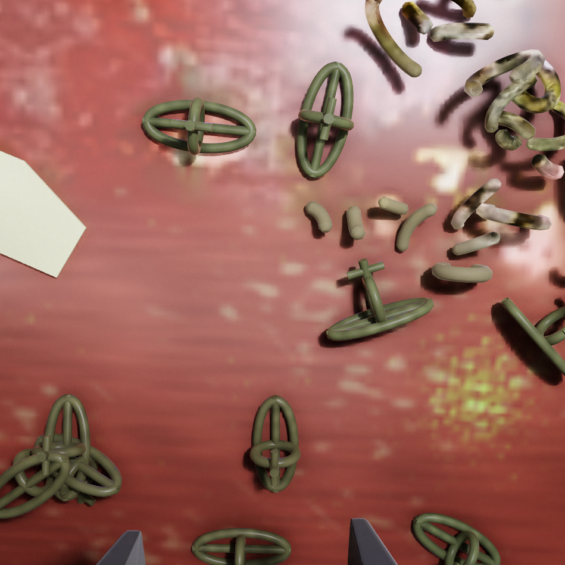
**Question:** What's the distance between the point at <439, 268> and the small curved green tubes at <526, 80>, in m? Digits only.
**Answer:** 0.051

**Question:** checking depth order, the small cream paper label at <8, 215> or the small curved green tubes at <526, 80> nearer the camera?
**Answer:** small curved green tubes

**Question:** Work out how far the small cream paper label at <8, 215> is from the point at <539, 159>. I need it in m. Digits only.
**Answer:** 0.140

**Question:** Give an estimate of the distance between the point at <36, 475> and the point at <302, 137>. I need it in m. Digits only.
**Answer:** 0.116

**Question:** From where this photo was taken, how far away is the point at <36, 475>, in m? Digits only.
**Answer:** 0.180

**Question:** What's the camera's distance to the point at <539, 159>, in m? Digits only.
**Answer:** 0.166

